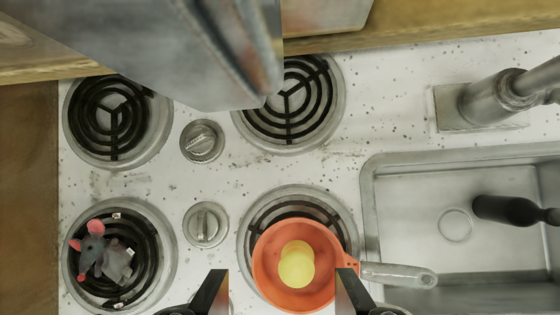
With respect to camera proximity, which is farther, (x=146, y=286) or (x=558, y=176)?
(x=558, y=176)

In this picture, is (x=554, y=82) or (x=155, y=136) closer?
(x=554, y=82)

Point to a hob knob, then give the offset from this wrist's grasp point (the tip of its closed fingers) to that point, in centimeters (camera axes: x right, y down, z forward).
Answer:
[200,138], offset (-8.8, -7.8, 19.3)

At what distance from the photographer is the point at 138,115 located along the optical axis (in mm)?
336

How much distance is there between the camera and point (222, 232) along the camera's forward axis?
32.6cm

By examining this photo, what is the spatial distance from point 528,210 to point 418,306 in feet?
0.490

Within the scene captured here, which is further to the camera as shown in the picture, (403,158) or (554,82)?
(403,158)

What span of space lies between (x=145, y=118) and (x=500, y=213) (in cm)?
40.4

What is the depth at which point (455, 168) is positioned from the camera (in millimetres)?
376

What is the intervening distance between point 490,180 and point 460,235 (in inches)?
3.15

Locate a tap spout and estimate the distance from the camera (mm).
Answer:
(520, 85), 233 mm

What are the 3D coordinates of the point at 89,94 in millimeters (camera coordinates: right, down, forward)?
(-222, -73, 342)

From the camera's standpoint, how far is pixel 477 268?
0.367 metres

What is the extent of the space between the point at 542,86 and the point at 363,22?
0.720ft

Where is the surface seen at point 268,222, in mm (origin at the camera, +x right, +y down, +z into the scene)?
(-12, 70, 313)

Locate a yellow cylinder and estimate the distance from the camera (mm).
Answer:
[292,272], 253 mm

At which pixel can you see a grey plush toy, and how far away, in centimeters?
(110, 265), 30.7 centimeters

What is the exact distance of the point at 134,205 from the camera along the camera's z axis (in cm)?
33.0

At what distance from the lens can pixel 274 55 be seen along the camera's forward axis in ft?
0.122

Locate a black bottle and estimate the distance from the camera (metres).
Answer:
[510, 209], 0.305 metres

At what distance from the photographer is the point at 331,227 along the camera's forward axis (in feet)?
1.034

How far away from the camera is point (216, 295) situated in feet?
0.327
